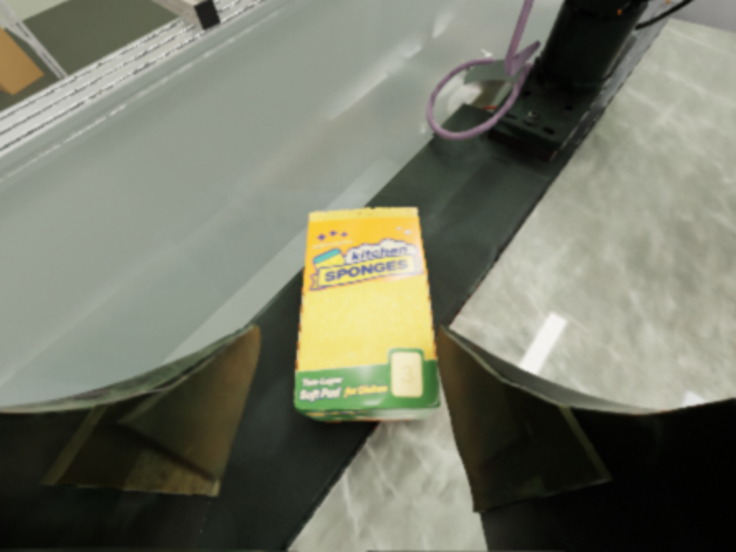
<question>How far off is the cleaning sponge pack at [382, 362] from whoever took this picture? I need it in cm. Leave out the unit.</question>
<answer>15</answer>
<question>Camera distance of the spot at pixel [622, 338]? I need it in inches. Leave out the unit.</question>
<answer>9</answer>
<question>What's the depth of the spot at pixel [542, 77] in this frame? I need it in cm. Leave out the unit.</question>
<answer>31</answer>
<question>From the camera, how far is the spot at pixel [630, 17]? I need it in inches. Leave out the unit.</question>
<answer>10</answer>
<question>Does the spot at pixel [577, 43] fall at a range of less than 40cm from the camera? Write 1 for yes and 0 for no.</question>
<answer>1</answer>
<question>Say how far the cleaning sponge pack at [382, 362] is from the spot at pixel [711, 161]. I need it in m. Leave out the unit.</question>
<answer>0.37</answer>
